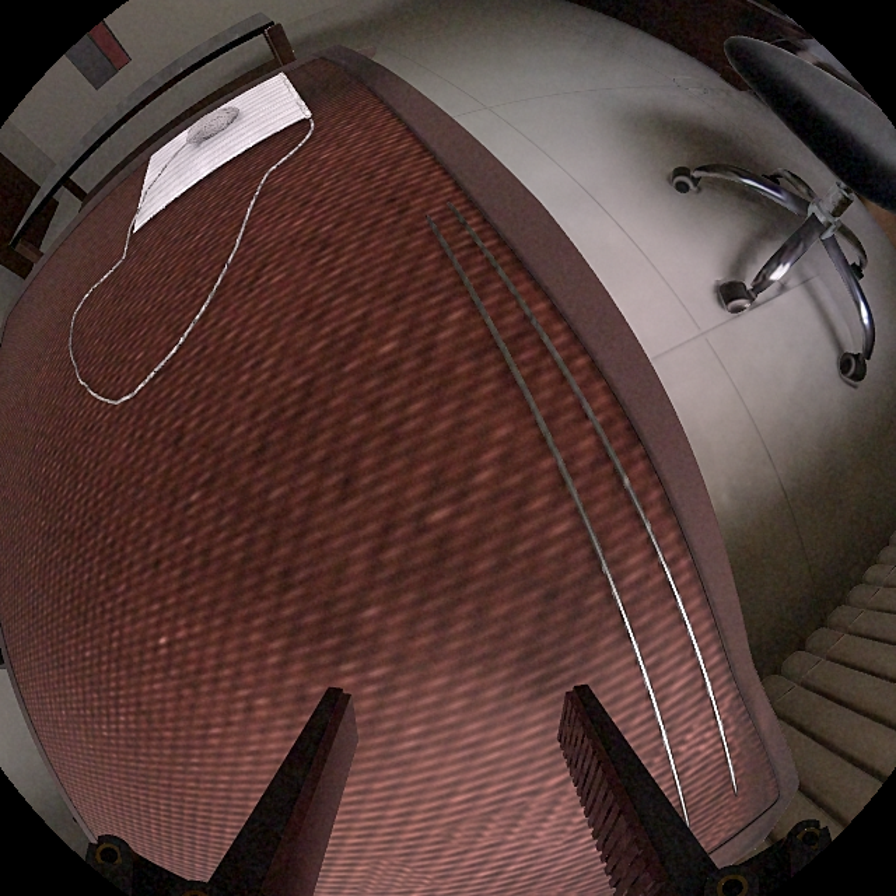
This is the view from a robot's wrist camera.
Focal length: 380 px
(1) To point the jaws dead-on at the white knitted fabric near (262, 112), how much should they move horizontally and vertically in the gripper frame?
a) 16 centimetres to the right, 37 centimetres up
b) 16 centimetres to the right, 37 centimetres down
c) 16 centimetres to the left, 37 centimetres down
d) 16 centimetres to the left, 37 centimetres up
Solution: d
(2) Along the line the hand is pointing, how far ahead of the fingertips does the grey metal knitting needle near (591, 529) lie?
a) 2 centimetres
b) 4 centimetres
Solution: a
(3) Left or right: which way must the jaws travel to line up with the grey metal knitting needle near (591, 529)?
a) left
b) right
Solution: b
(4) After a 6 centimetres push forward along its pointing axis, is the end effector still shy of the small white yarn ball?
a) Yes
b) No
Solution: a
(5) Along the direction of approach, how far does the white knitted fabric near (262, 112) lie ahead of the tips?
a) 2 centimetres
b) 6 centimetres
c) 12 centimetres
d) 3 centimetres
Solution: c
(6) Horizontally speaking, is the point at (517, 612) right of the tool tip?
a) No
b) Yes
Solution: b
